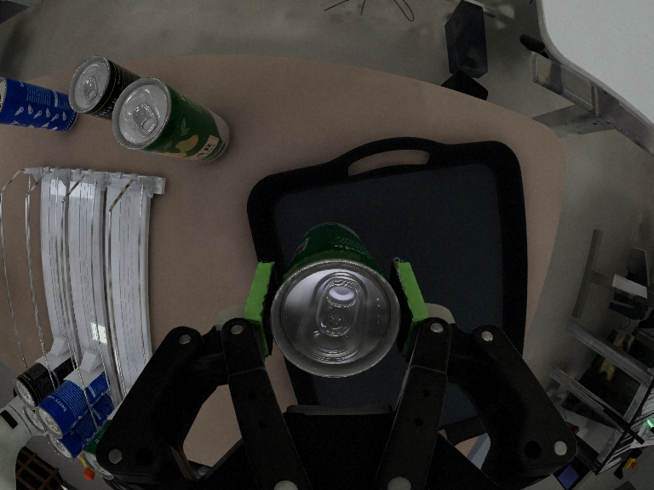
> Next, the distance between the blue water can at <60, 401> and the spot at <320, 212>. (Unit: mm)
410
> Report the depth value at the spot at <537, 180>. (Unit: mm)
294
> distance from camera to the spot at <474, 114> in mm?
282
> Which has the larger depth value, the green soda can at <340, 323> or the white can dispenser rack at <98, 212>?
white can dispenser rack
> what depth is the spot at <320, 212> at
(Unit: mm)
300
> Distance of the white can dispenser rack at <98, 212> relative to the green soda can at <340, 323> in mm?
346
